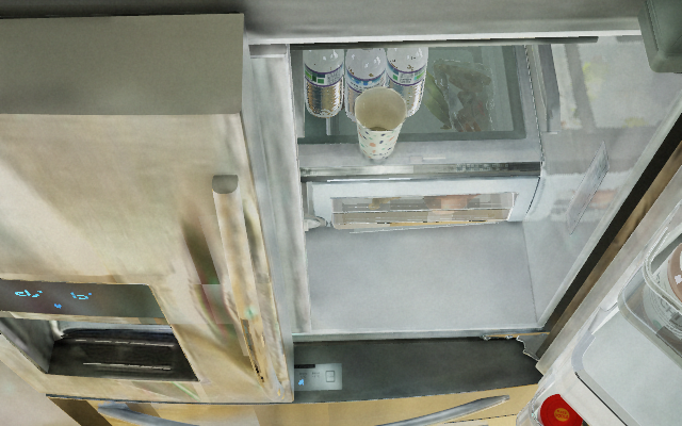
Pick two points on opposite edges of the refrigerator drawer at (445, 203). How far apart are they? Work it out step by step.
Real size: about 38.2 cm
Edge pixels: (313, 207), (532, 201)
Size in the image = sqrt((532 - 313)^2 + (207 - 201)^2) = 219 px
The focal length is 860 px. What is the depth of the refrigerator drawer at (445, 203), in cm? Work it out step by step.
Distance from the camera = focal length * real size / size in the image = 860 * 38.2 / 219 = 150.0 cm
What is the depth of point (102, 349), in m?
1.386
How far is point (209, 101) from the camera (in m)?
0.681
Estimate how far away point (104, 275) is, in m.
0.971
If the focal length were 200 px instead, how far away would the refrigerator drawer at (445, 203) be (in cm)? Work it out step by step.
Distance from the camera = focal length * real size / size in the image = 200 * 38.2 / 219 = 34.9 cm
